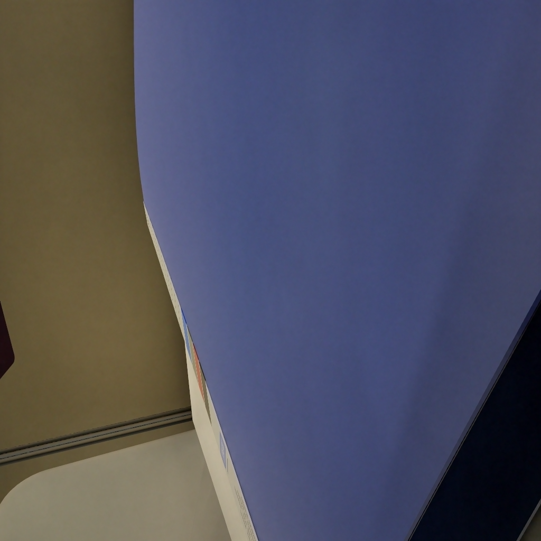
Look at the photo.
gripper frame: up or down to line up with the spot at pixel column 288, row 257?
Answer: down
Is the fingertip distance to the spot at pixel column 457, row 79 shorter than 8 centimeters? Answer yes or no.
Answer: yes
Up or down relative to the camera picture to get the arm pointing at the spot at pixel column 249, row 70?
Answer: up
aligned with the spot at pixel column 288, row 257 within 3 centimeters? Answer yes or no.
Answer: yes
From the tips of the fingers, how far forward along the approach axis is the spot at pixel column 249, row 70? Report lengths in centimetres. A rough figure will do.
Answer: 7 centimeters
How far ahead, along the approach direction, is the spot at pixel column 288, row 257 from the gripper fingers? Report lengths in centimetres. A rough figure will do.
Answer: 4 centimeters
